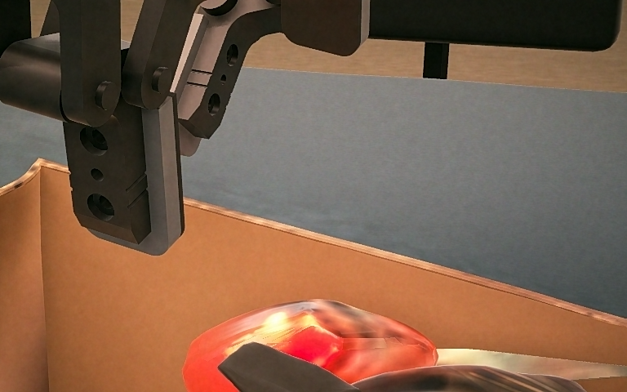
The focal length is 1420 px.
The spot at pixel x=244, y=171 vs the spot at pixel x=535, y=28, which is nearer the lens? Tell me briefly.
Going with the spot at pixel x=244, y=171.
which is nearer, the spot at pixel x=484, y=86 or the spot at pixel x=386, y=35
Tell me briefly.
Should be the spot at pixel x=484, y=86.
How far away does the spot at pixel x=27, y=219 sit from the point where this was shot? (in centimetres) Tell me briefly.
Somewhere near 44.2cm.
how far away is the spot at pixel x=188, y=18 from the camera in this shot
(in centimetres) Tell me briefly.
Roughly 27.4cm.
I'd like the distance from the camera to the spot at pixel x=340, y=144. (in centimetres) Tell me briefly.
Roughly 90.2cm.
